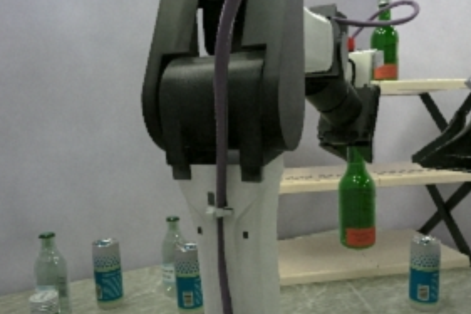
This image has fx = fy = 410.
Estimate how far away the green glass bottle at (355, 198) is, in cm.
63.5
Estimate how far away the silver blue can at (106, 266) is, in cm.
81.4
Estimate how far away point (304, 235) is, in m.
1.279
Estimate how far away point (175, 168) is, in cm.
26.4
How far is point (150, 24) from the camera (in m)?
0.983
